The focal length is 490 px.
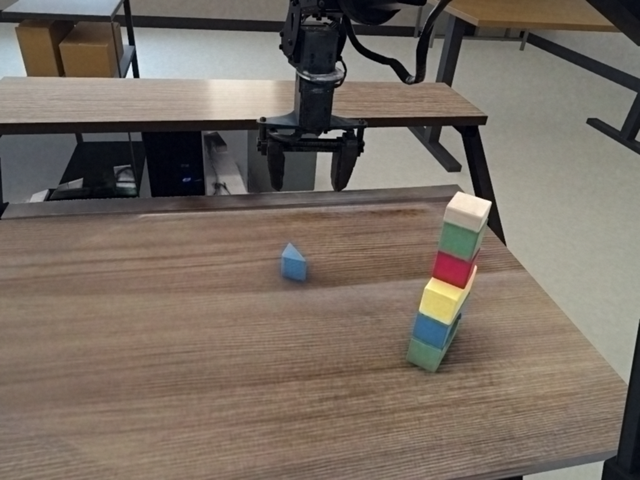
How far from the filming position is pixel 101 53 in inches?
65.34

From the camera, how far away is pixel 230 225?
24.98 inches

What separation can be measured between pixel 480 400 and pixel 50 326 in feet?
1.335

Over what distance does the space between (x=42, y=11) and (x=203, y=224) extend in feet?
4.508

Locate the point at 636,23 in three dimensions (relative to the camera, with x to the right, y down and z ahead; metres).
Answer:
(0.095, -0.065, 0.146)

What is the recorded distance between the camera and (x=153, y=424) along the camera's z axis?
1.283 feet

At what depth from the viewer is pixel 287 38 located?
1.344 ft

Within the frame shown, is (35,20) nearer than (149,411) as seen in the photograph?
No

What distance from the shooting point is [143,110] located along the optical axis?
584 millimetres

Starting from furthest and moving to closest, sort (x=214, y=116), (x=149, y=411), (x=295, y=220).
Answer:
(x=295, y=220)
(x=214, y=116)
(x=149, y=411)

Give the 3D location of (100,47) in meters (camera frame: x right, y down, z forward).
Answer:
(-0.743, -0.652, 1.648)

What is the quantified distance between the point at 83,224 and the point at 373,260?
0.364 metres

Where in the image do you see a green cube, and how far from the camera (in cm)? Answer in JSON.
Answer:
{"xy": [462, 240], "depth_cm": 39.5}

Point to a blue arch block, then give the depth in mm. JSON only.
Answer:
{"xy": [439, 332], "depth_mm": 432}

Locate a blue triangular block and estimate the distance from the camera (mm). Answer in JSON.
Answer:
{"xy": [292, 267], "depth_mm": 543}

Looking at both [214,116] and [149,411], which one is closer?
[149,411]

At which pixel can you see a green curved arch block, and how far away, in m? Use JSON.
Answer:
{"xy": [425, 355], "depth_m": 0.451}

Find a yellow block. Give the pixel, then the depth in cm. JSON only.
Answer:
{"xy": [440, 309], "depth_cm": 42.0}

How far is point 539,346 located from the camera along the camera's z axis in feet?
1.629

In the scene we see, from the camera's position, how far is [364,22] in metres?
0.325

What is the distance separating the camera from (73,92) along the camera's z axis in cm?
61.5

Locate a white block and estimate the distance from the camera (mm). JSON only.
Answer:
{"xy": [460, 212], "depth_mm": 382}

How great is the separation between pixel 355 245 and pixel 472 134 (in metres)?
0.245
